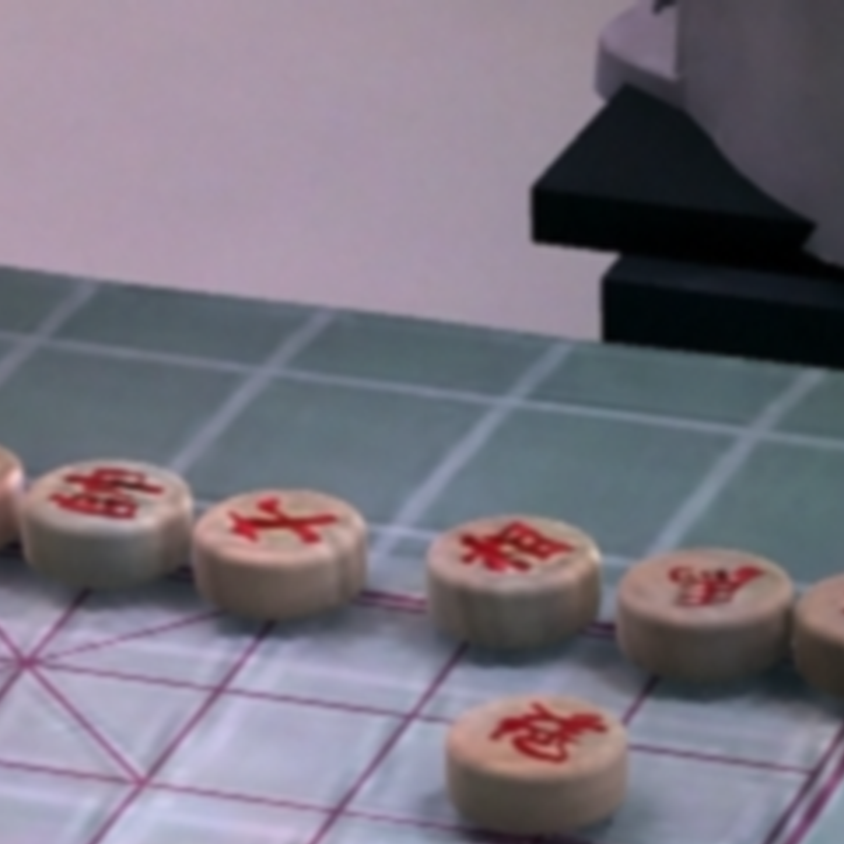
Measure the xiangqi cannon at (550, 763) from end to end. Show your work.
Real size ≈ 2.5 cm
Edge pixels: (444, 763), (630, 763)
Size in pixels = 630 - 444 = 186 px
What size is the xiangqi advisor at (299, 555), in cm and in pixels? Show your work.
Real size ≈ 2.5 cm
Edge pixels: (192, 555), (366, 555)
Size in pixels = 366 - 192 = 174 px
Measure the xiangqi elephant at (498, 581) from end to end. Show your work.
Real size ≈ 2.5 cm
Edge pixels: (423, 581), (602, 581)
Size in pixels = 602 - 423 = 179 px
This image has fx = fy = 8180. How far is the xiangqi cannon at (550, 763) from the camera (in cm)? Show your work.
Distance from the camera = focal length · real size / size in pixels = 8180 · 2.5 / 186 = 109.9 cm
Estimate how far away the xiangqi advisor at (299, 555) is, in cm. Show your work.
Distance from the camera = focal length · real size / size in pixels = 8180 · 2.5 / 174 = 117.5 cm
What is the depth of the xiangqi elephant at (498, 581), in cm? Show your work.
Distance from the camera = focal length · real size / size in pixels = 8180 · 2.5 / 179 = 114.2 cm
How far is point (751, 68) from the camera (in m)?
1.301
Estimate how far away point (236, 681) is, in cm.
116.6
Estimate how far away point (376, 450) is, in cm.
123.5
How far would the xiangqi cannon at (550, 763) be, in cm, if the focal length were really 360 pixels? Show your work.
Distance from the camera = focal length · real size / size in pixels = 360 · 2.5 / 186 = 4.8 cm
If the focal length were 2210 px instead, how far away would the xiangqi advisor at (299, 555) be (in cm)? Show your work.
Distance from the camera = focal length · real size / size in pixels = 2210 · 2.5 / 174 = 31.8 cm
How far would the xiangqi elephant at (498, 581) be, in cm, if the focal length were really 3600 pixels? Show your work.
Distance from the camera = focal length · real size / size in pixels = 3600 · 2.5 / 179 = 50.3 cm
